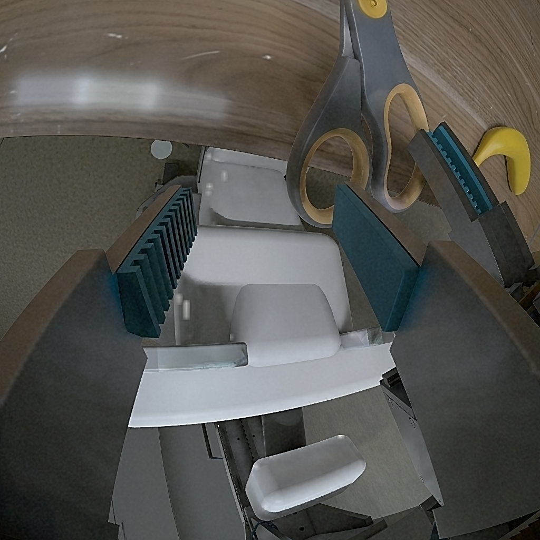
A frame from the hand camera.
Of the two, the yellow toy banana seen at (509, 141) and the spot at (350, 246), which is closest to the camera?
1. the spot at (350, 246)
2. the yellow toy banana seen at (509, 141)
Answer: 1. the spot at (350, 246)
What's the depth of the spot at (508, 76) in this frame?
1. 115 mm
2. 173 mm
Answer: 2. 173 mm
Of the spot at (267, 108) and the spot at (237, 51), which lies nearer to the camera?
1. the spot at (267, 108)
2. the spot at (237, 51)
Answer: 2. the spot at (237, 51)
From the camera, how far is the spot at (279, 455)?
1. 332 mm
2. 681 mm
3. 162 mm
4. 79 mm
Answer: 1. 332 mm
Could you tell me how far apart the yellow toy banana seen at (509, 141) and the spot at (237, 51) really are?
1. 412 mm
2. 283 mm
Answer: 2. 283 mm
